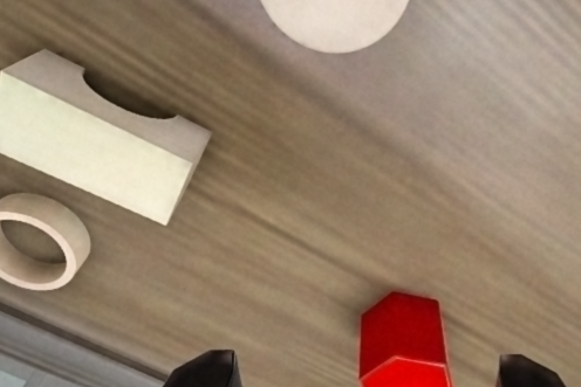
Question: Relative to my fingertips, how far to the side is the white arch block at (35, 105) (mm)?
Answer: 104 millimetres to the left, more or less.

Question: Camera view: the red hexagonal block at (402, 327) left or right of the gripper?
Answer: Going by the photo, right.

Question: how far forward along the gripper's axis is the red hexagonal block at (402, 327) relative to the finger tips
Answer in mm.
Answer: 89 millimetres from the fingertips.

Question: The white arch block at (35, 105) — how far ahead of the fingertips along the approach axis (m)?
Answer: Approx. 0.086 metres.

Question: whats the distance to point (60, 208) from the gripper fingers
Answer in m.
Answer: Point (60, 208) is 0.169 metres away.

